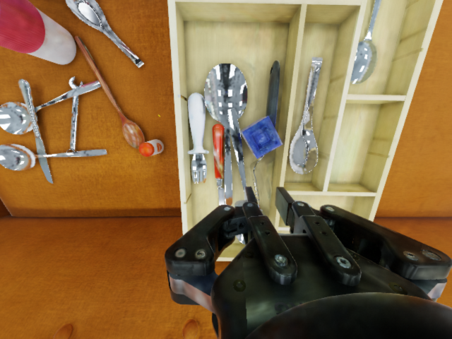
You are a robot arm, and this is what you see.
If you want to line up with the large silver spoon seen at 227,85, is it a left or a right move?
Left

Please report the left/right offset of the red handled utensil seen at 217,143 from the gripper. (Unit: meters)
Left 0.05 meters

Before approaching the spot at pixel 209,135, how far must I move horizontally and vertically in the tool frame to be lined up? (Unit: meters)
Left 0.07 meters, up 0.06 meters

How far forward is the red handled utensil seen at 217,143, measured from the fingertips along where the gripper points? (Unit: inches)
3 inches

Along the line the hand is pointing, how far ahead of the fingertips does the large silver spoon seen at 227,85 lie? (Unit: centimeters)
9 centimeters

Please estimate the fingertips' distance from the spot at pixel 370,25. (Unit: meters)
0.26 meters

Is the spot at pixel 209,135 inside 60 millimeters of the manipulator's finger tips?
No

